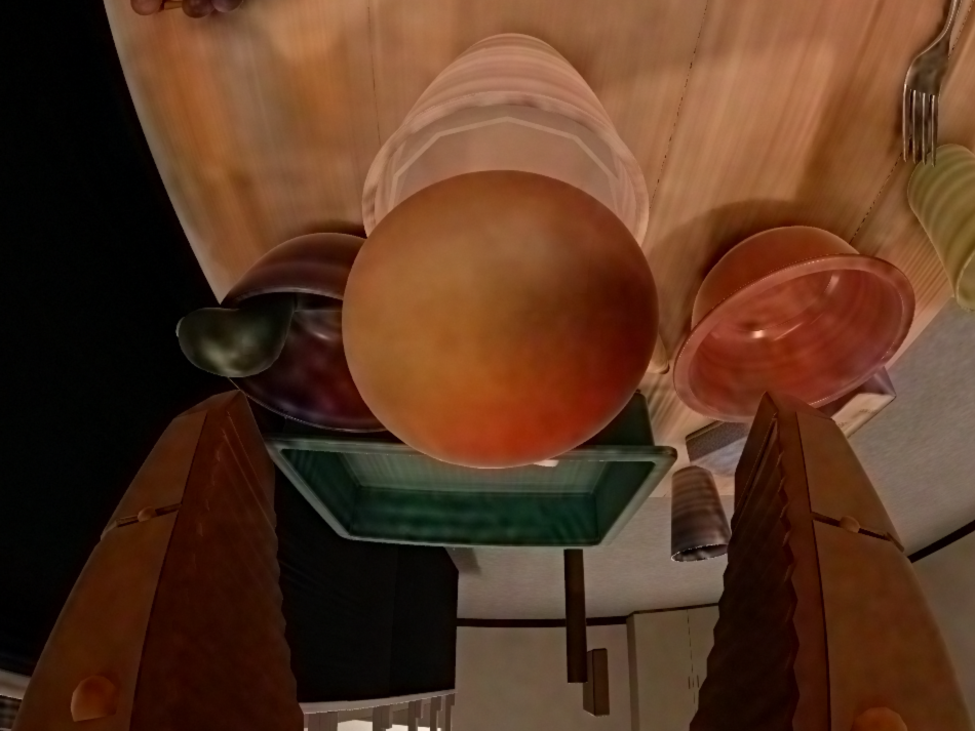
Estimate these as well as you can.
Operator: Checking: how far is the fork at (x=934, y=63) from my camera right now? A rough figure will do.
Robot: About 16 cm
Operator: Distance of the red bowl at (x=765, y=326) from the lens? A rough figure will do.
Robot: About 34 cm
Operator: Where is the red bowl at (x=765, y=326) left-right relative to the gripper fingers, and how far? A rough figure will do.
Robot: Right 18 cm
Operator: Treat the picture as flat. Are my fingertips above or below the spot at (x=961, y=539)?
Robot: Above
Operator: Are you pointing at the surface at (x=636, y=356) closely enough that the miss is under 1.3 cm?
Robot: No
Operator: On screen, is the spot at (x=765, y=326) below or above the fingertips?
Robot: Above
